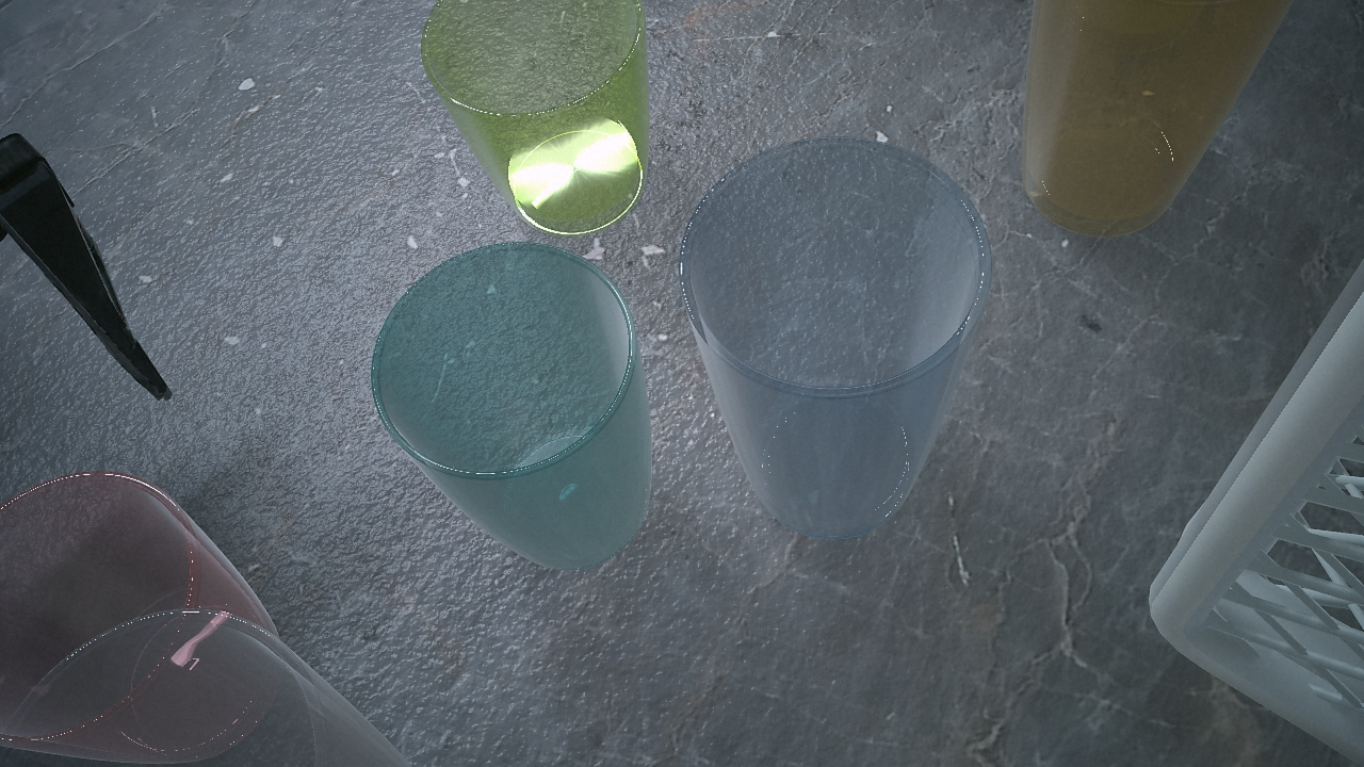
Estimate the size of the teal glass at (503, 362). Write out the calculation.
Physical span ≈ 11.1 cm
Edge pixels: (419, 279), (647, 506)
Apparent span = sqrt((647 - 419)^2 + (506 - 279)^2) = 322 px
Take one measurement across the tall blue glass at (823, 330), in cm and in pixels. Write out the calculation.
Physical span ≈ 8.1 cm
Edge pixels: (678, 279), (958, 379)
Apparent span = sqrt((958 - 678)^2 + (379 - 279)^2) = 297 px
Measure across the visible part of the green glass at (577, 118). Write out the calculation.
Physical span ≈ 7.8 cm
Edge pixels: (451, 118), (649, 118)
Apparent span = 649 - 451 = 198 px
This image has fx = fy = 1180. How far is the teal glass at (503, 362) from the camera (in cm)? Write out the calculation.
Depth = focal length * physical span / apparent span = 1180 * 11.1 / 322 = 40.7 cm
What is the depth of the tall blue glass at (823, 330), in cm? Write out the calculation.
Depth = focal length * physical span / apparent span = 1180 * 8.1 / 297 = 32.2 cm
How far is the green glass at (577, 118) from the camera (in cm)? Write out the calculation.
Depth = focal length * physical span / apparent span = 1180 * 7.8 / 198 = 46.5 cm
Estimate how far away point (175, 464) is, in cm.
47.7
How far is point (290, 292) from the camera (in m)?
0.511
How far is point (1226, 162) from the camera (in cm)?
48.9
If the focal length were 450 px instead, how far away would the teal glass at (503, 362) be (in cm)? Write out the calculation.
Depth = focal length * physical span / apparent span = 450 * 11.1 / 322 = 15.5 cm
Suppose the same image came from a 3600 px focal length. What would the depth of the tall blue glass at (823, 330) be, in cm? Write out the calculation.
Depth = focal length * physical span / apparent span = 3600 * 8.1 / 297 = 98.2 cm
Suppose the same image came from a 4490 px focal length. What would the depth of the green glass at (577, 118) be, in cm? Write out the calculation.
Depth = focal length * physical span / apparent span = 4490 * 7.8 / 198 = 176.9 cm
